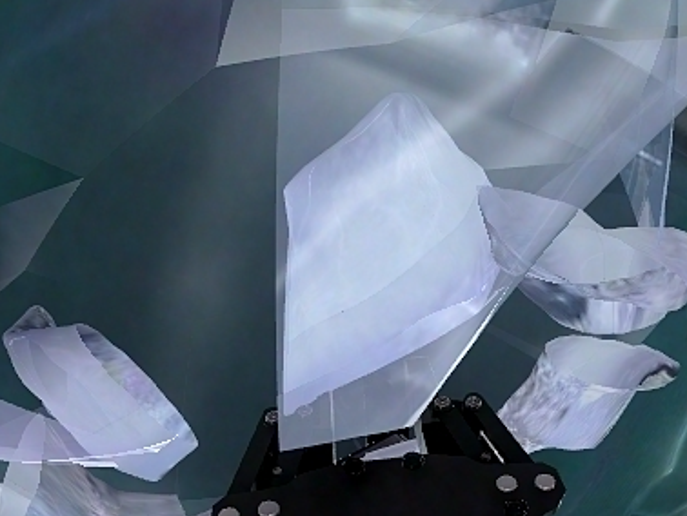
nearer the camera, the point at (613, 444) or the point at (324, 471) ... The point at (324, 471)
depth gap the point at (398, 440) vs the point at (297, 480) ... 64 mm
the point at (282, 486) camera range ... 120 mm
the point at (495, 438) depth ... 135 mm
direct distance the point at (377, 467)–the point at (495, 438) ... 37 mm
